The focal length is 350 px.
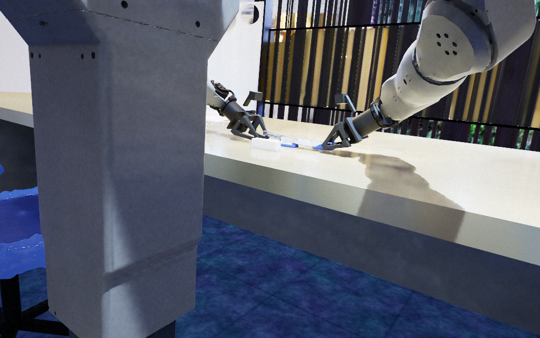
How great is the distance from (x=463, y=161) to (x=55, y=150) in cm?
100.2

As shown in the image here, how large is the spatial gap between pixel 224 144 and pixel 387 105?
0.436 meters

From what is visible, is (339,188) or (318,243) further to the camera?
(318,243)

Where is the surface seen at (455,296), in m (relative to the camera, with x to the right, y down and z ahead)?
(0.576, 0.395, 1.095)

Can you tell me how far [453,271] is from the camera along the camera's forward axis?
1.091m

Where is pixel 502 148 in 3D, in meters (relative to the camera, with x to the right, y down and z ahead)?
(0.964, -0.086, 1.463)

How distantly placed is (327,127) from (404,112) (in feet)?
3.618

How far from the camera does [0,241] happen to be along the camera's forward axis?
0.943m

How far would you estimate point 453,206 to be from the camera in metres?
0.547

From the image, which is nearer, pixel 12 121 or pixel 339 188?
pixel 339 188

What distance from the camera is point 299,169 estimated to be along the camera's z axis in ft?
2.383

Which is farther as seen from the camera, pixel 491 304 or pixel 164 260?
pixel 491 304

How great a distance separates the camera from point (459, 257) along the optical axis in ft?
3.527

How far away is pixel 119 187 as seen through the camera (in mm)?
410

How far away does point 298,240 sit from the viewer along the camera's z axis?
1413 millimetres

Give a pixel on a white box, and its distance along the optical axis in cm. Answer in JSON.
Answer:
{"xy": [259, 142], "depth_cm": 95.1}

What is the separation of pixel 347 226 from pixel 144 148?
3.229 ft

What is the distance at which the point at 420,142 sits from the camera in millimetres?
1440
